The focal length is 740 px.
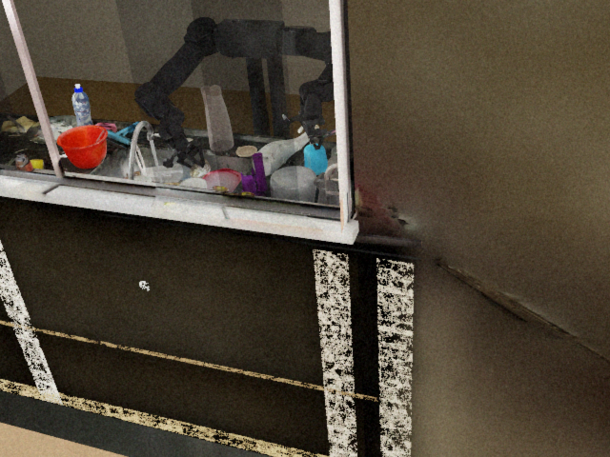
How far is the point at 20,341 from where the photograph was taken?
299.4 cm

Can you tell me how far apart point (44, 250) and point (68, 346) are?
48.4 cm

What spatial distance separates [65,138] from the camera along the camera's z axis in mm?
2672

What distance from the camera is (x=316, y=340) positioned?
2427 mm

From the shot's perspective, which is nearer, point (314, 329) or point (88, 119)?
point (314, 329)

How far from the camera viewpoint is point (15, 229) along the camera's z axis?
2.60 m

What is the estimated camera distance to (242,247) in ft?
7.53

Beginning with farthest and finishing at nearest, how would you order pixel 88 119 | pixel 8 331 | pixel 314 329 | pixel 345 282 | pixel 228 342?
pixel 8 331 > pixel 88 119 > pixel 228 342 > pixel 314 329 > pixel 345 282

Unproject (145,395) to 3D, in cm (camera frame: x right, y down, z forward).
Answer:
(-63.7, 66.7, 292.7)

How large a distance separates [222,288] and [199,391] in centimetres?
57.6

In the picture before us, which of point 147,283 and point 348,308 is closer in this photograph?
point 348,308

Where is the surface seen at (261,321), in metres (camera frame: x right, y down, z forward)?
(-0.145, 0.310, 2.460)

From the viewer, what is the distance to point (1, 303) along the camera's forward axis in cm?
288.4

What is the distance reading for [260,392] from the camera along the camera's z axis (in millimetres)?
2679

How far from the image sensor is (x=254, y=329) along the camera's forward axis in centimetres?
249.5

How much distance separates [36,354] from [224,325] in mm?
977

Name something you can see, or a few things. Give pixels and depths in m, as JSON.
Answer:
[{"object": "clear plastic bottle", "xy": [83, 98], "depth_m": 2.716}, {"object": "orange red container", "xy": [77, 139], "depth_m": 2.716}]

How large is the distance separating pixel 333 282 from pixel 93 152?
3.298 ft
